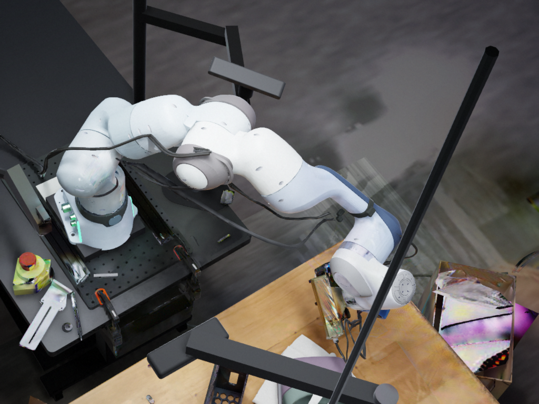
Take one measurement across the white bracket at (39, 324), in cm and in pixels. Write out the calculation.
Physical span ≈ 17.2 cm
Edge pixels: (25, 347), (64, 285)
Span in the image = √((64 - 25)² + (347 - 285)²) = 73 px
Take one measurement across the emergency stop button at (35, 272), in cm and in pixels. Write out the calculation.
Physical span ≈ 9.5 cm
Edge pixels: (31, 294), (38, 256)
Span in the image = √((38 - 31)² + (294 - 256)²) = 39 px
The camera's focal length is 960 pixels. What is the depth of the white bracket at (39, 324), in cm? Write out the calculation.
Depth = focal length × physical span / span in the image = 960 × 17.2 / 73 = 226.2 cm
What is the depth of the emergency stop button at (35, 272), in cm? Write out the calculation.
Depth = focal length × physical span / span in the image = 960 × 9.5 / 39 = 233.8 cm
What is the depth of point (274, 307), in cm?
236.8
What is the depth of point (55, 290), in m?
2.34
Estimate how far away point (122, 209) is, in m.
2.27
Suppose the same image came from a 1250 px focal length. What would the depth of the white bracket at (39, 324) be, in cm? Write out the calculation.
Depth = focal length × physical span / span in the image = 1250 × 17.2 / 73 = 294.5 cm
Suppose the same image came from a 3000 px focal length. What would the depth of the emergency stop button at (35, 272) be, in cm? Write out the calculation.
Depth = focal length × physical span / span in the image = 3000 × 9.5 / 39 = 730.8 cm
